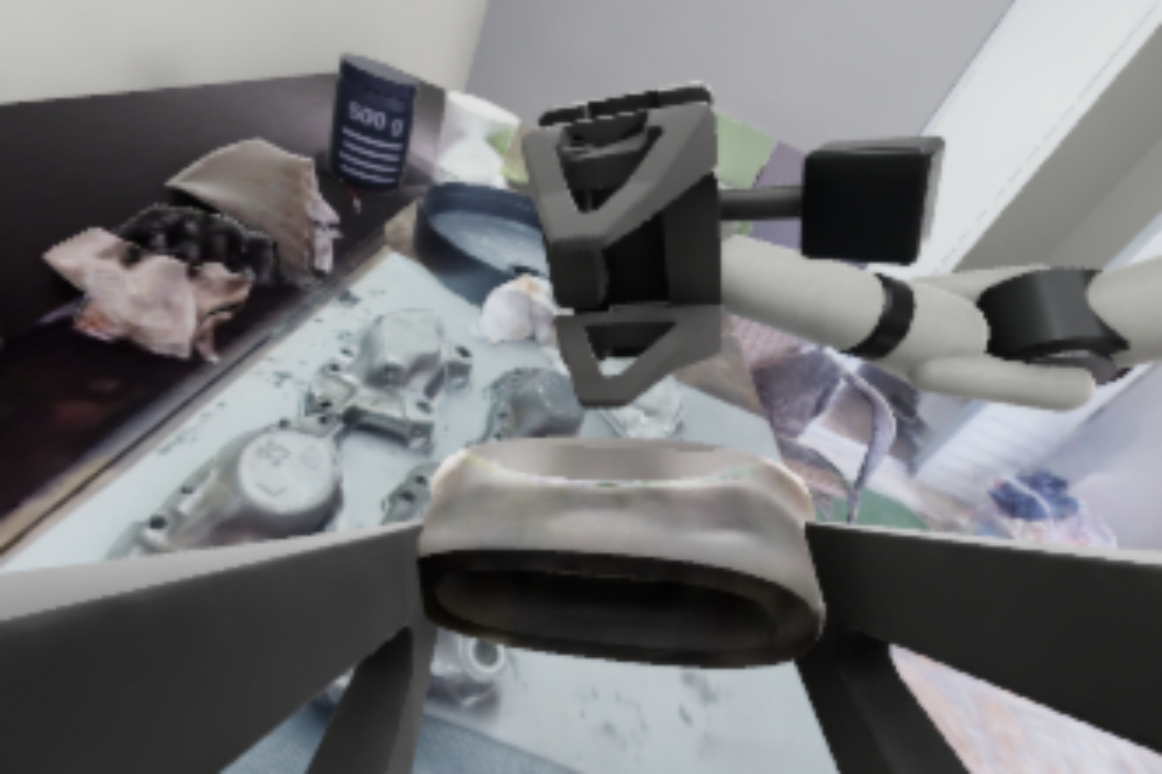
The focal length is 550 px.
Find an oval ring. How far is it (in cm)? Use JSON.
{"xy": [554, 530], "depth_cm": 5.6}
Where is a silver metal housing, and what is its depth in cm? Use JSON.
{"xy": [397, 379], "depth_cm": 33.4}
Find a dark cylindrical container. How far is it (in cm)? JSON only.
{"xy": [365, 89], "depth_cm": 58.3}
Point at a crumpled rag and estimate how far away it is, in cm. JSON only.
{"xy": [103, 260], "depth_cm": 33.2}
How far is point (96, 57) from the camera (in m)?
0.599
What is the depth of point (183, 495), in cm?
23.4
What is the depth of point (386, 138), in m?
0.614
